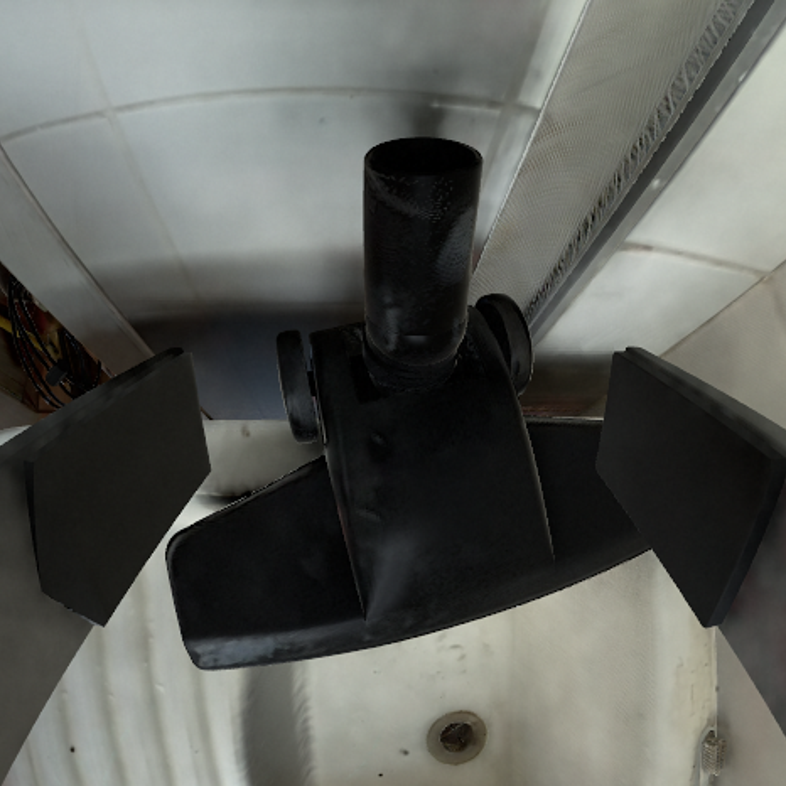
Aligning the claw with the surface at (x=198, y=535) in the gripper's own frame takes 9.0 cm to the left and 8.0 cm down.
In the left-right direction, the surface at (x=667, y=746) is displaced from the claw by 15.1 cm to the right.
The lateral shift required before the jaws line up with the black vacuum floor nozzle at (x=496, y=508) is 3.6 cm to the right.
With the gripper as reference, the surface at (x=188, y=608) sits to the left.
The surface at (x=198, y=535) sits 13.5 cm from the gripper's fingertips.
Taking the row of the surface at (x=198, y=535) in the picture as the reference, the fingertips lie above it.
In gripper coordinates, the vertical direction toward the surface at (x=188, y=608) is down.
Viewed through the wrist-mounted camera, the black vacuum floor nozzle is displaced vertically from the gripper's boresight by 6.8 cm down.
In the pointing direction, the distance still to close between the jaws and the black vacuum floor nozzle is 6.5 cm.
